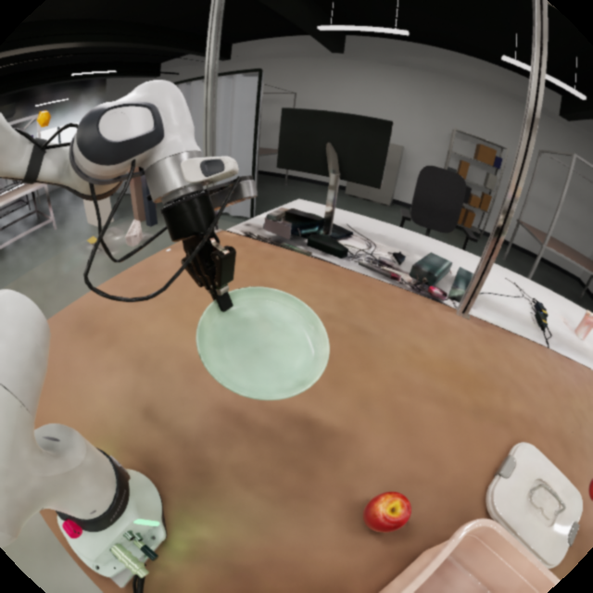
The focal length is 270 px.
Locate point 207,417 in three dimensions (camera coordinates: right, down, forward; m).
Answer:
(-0.183, 0.247, 0.488)

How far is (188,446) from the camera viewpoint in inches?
16.87

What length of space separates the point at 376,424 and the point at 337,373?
6.21 inches

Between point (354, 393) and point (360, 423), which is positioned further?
point (354, 393)

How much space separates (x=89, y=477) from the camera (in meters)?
0.180

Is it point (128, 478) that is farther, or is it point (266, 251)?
point (266, 251)

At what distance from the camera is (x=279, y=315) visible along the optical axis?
441 millimetres

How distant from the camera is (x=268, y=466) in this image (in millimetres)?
420

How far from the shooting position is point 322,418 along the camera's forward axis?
51.6 centimetres

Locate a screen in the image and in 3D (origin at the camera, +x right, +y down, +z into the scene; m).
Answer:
[332,147], at (0.157, -0.656, 1.049)

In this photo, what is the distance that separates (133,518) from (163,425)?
0.757 feet

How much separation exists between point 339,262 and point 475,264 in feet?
2.801

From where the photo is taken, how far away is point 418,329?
77.3 centimetres

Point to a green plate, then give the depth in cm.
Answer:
[248, 356], 37.6 cm

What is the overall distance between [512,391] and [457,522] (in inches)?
17.60

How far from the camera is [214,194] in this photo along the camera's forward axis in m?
0.397

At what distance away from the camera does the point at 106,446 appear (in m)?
0.381

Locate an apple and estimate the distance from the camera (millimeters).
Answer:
(376, 512), 307 millimeters

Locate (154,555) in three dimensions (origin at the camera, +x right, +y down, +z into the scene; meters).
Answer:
(-0.209, 0.381, 0.219)

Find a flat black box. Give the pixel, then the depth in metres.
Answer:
[308,219], 1.170 metres
